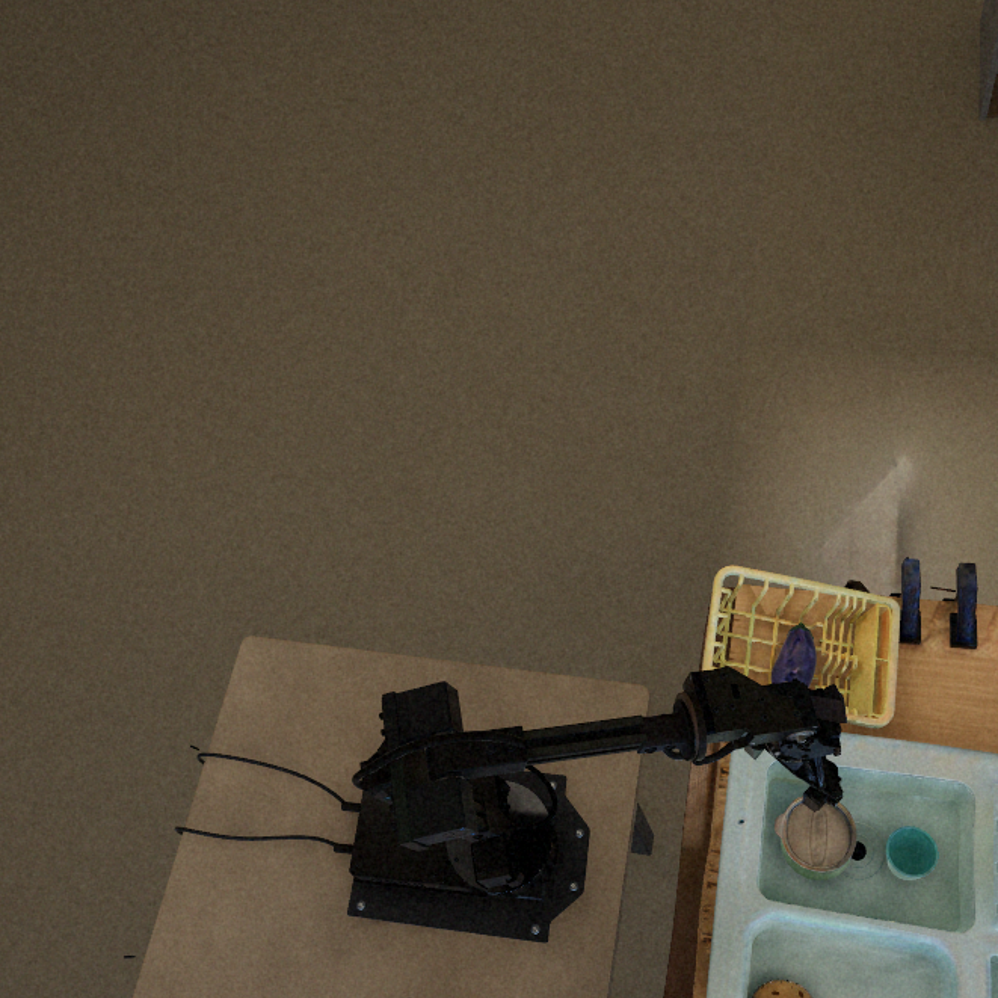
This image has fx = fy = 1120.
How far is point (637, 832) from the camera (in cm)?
162.2
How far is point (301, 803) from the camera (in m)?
1.180
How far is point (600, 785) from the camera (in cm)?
112.4
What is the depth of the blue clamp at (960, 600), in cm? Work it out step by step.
True span ≈ 8.1 cm
Endpoints: (960, 563), (960, 647)
Span in the image = 647 − 563 = 84 px
Depth = focal length × true span / span in the image = 1120 × 8.1 / 84 = 108.0 cm
